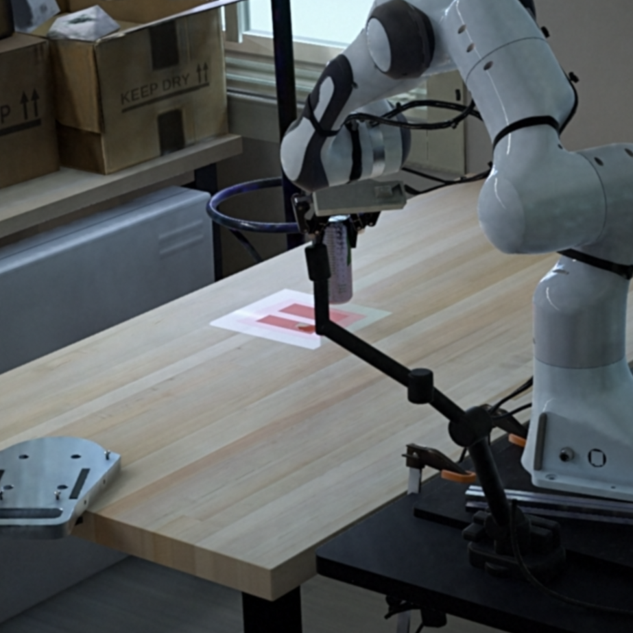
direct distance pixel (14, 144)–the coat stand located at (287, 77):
54 centimetres
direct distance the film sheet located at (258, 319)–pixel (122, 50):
97 centimetres
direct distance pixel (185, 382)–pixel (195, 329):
22 centimetres
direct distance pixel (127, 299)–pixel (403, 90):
142 centimetres
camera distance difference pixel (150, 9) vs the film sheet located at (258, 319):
110 centimetres
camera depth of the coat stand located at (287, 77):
430 centimetres
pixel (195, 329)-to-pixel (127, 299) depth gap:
82 centimetres
